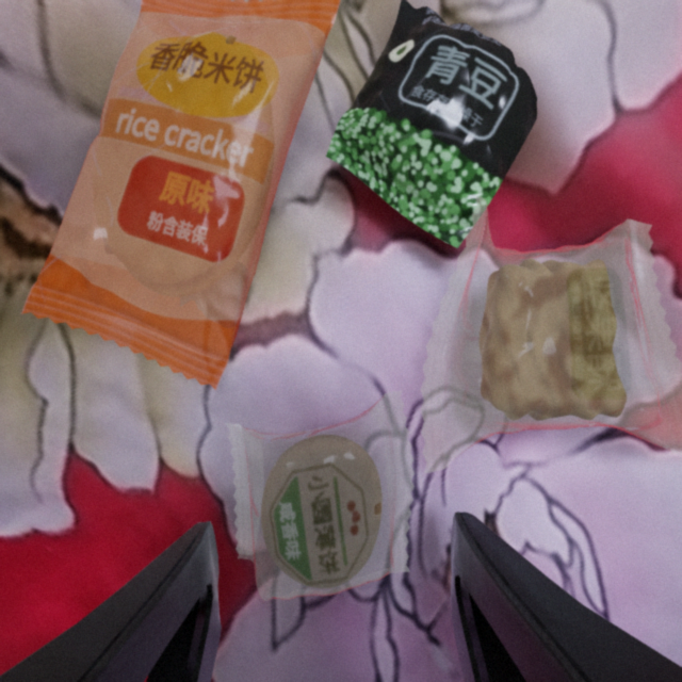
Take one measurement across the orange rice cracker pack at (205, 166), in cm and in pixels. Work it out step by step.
Physical span ≈ 4.4 cm
Edge pixels: (100, 126), (274, 193)
Apparent span = √((274 - 100)² + (193 - 126)²) = 186 px
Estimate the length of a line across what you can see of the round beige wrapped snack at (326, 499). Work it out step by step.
Physical span ≈ 4.6 cm
Edge pixels: (236, 517), (413, 483)
Apparent span = √((413 - 236)² + (517 - 483)²) = 180 px
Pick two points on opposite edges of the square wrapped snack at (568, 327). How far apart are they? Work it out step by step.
Physical span ≈ 5.7 cm
Edge pixels: (432, 335), (666, 323)
Apparent span = √((666 - 432)² + (335 - 323)²) = 234 px
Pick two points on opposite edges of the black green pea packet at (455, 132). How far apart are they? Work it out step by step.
Physical span ≈ 4.4 cm
Edge pixels: (365, 82), (512, 164)
Apparent span = √((512 - 365)² + (164 - 82)²) = 168 px
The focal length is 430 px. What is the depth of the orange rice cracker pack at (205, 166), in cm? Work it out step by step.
Depth = focal length · physical span / apparent span = 430 · 4.4 / 186 = 10.2 cm
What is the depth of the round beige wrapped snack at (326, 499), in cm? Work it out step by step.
Depth = focal length · physical span / apparent span = 430 · 4.6 / 180 = 11.0 cm
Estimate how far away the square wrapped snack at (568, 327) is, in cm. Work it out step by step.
Depth = focal length · physical span / apparent span = 430 · 5.7 / 234 = 10.5 cm
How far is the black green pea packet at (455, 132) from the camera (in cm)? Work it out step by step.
Depth = focal length · physical span / apparent span = 430 · 4.4 / 168 = 11.3 cm
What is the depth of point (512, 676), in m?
0.075
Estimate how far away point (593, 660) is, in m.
0.050
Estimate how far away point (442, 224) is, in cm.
11.3
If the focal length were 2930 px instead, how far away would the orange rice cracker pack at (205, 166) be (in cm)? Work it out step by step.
Depth = focal length · physical span / apparent span = 2930 · 4.4 / 186 = 69.3 cm
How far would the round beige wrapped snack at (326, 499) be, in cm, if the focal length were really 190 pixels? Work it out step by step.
Depth = focal length · physical span / apparent span = 190 · 4.6 / 180 = 4.9 cm
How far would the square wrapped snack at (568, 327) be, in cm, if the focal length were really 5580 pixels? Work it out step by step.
Depth = focal length · physical span / apparent span = 5580 · 5.7 / 234 = 135.9 cm
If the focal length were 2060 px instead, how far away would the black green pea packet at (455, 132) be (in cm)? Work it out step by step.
Depth = focal length · physical span / apparent span = 2060 · 4.4 / 168 = 54.0 cm
